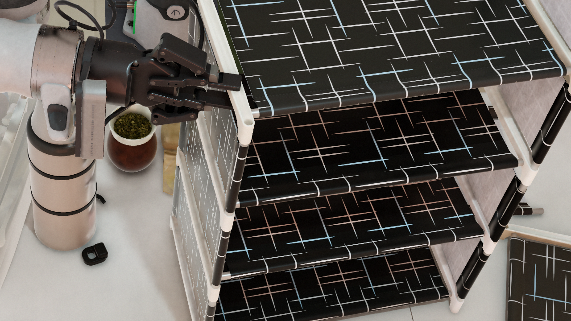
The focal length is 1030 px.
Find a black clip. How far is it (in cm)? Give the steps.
Position in the image: (102, 254)
Edge pixels: (82, 259), (106, 250)
Apparent size = √((106 − 82)² + (259 − 250)²) = 26 px
Physical size ≈ 4.3 cm
Distance = focal length × physical size ÷ apparent size = 1030 × 4.3 ÷ 26 = 170.3 cm
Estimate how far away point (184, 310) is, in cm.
167.9
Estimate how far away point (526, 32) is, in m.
1.353
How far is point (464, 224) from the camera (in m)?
1.604
